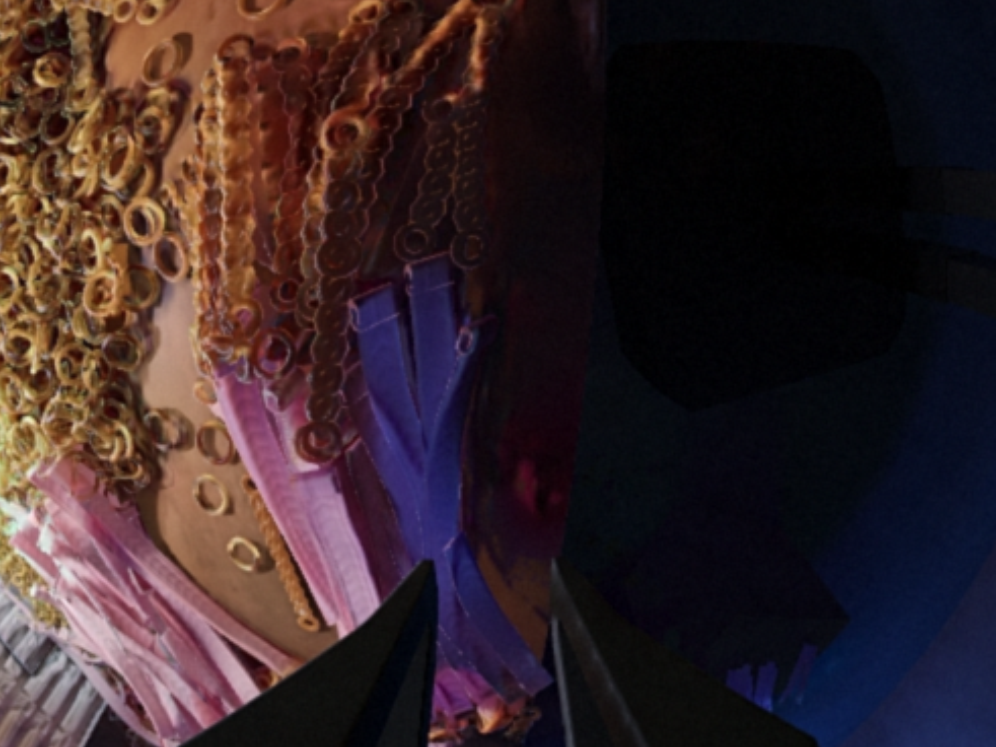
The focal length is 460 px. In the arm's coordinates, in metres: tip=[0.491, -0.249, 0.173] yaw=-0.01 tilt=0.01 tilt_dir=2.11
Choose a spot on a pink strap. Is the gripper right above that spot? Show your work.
Pink strap: pixel (100, 508)
Spot straight below the gripper: (492, 385)
Gap right in the image ≈ -0.281 m
Gap up in the image ≈ -0.077 m
Image right, in the arm's axes = (cos(yaw), sin(yaw)) = (cos(-0.01), sin(-0.01)) = (1.000, -0.010)
Image up, in the arm's axes = (-sin(yaw), cos(yaw)) = (0.010, 1.000)
Move = gap right * image right + gap up * image up = -0.281 * (1.000, -0.010) + (-0.077) * (0.010, 1.000) = (-0.282, -0.074) m
New position = tip + move = (0.491, -0.249) + (-0.282, -0.074) = (0.209, -0.323) m
Distance to move = sqrt((-0.282)^2 + (-0.074)^2) = 0.292 m
Lined up (within 0.02 m)? 0.292 >= 0.02, so no
